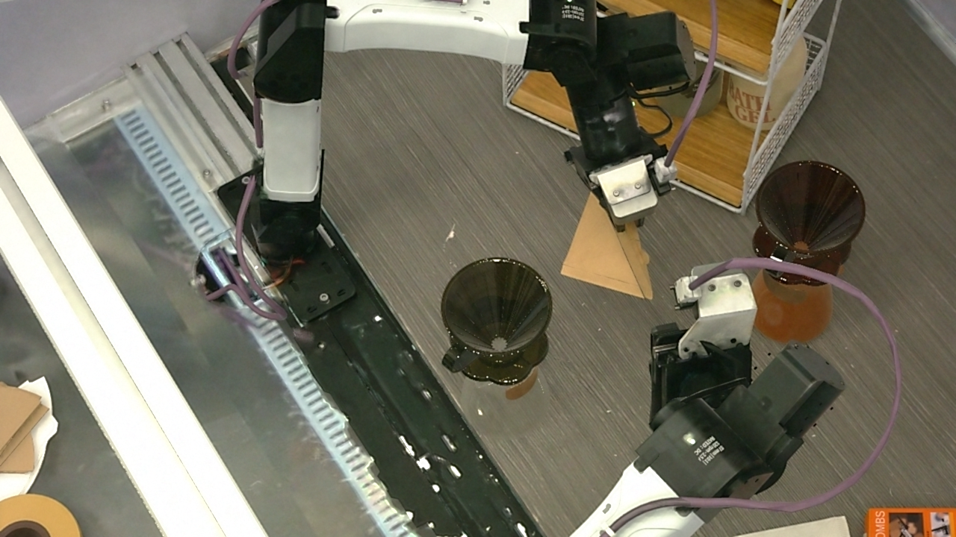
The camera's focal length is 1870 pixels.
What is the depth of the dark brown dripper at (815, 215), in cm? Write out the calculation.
Actual size ≈ 10.5 cm
Opposite edges: (755, 200), (861, 227)
Apparent size = √((861 - 755)² + (227 - 200)²) = 109 px
Depth = focal length × actual size / apparent size = 1870 × 10.5 / 109 = 180.1 cm
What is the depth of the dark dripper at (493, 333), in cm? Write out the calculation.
Actual size ≈ 12.2 cm
Opposite edges: (489, 381), (501, 257)
Apparent size = √((501 - 489)² + (381 - 257)²) = 125 px
Depth = focal length × actual size / apparent size = 1870 × 12.2 / 125 = 182.5 cm
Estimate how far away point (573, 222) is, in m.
2.052
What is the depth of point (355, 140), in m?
2.114
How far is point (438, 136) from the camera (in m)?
2.112
